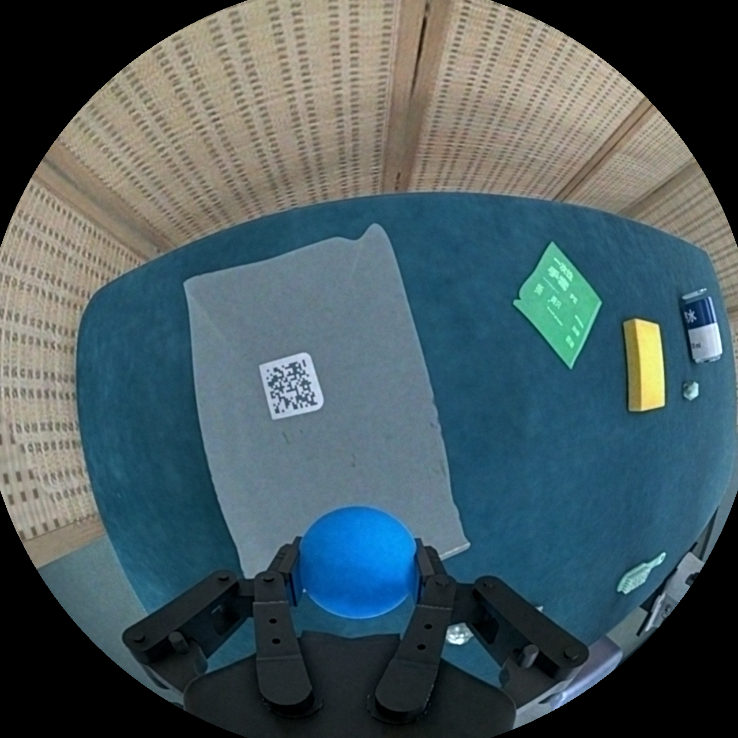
nearest to cam (the blue ball at column 355, row 571|the green packet at column 564, row 329) = blue ball
depth offset point column 197, row 153 relative to the yellow sponge at column 647, row 354 (centimeters) = 4.8
point column 91, row 432 observed depth (centimeters) = 17.9
depth at point column 153, row 424 (centimeters) = 18.3
farther target (point column 411, row 94, point column 443, row 280) = point column 411, row 94
camera range to point column 291, row 358 (centimeters) = 18.3
